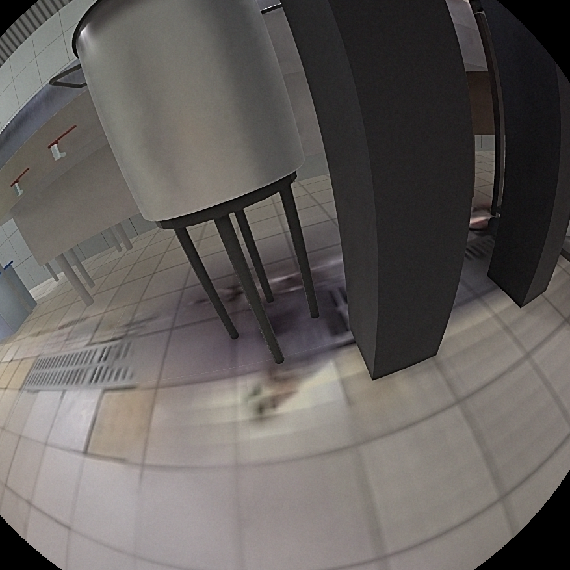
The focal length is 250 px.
Does the gap between the lens and the black stool near column 222, row 214 exceed 60 centimetres?
Options: No | Yes

No

Give an estimate of the distance between the steel stock pot near column 169, row 34 and the black stool near column 222, row 214.
Options: 12 centimetres | 23 centimetres

23 centimetres

what is distance between the spot at pixel column 422, row 108 and the spot at pixel column 285, row 171
Options: 18 centimetres | 11 centimetres | 4 centimetres | 6 centimetres

18 centimetres

how far away is the steel stock pot near column 169, row 34 from the camera in this shot
Options: 14 centimetres | 6 centimetres | 9 centimetres

14 centimetres

What's the distance from my viewpoint to the spot at pixel column 285, row 171?
Options: 51 centimetres | 28 centimetres

28 centimetres

Compute the norm of the vector from the spot at pixel column 342, row 198 to the spot at pixel column 182, row 179.
Options: 40 centimetres | 20 centimetres

20 centimetres

Compare the depth of the spot at pixel column 458, row 193 and the spot at pixel column 267, row 335; which is closer to the camera?
Options: the spot at pixel column 267, row 335 | the spot at pixel column 458, row 193

the spot at pixel column 458, row 193

